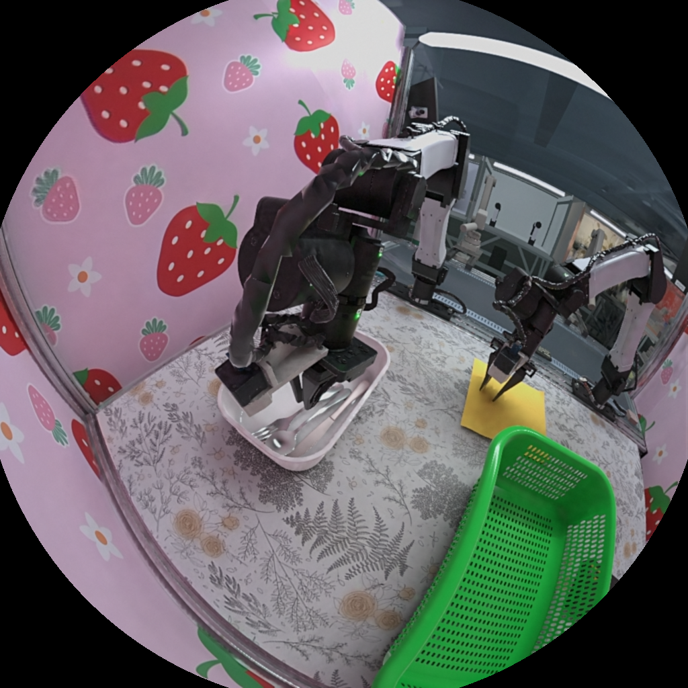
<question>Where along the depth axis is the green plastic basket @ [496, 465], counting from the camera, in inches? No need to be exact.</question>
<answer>8 in</answer>
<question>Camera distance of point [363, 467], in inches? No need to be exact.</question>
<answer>12 in</answer>
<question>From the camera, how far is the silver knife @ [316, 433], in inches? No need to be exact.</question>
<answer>13 in</answer>
